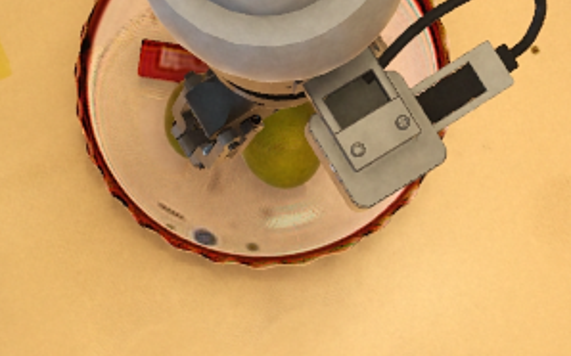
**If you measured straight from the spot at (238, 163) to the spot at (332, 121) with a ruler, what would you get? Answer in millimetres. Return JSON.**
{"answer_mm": 339}

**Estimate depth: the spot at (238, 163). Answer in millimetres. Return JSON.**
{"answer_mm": 845}

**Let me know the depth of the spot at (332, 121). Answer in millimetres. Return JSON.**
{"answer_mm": 510}

